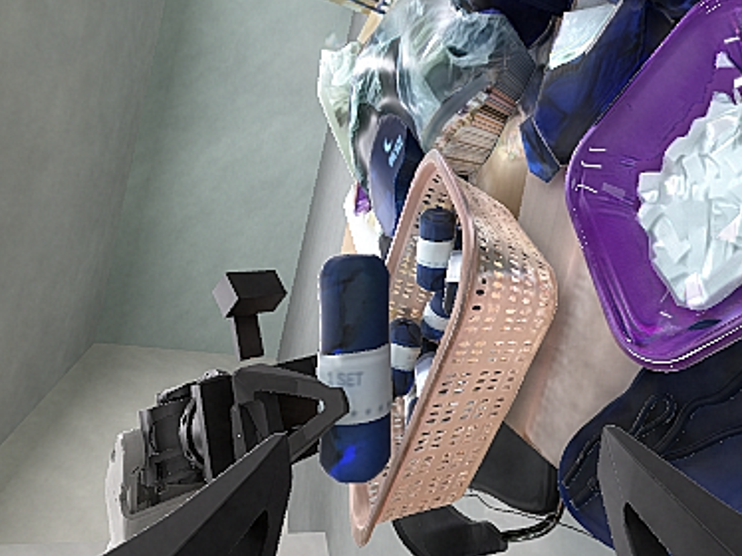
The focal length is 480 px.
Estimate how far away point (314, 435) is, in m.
0.277
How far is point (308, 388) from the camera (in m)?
0.282
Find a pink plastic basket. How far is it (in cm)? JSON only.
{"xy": [508, 304], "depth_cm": 38.9}
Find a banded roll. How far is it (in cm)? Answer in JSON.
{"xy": [344, 318], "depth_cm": 27.7}
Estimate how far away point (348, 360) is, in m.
0.274
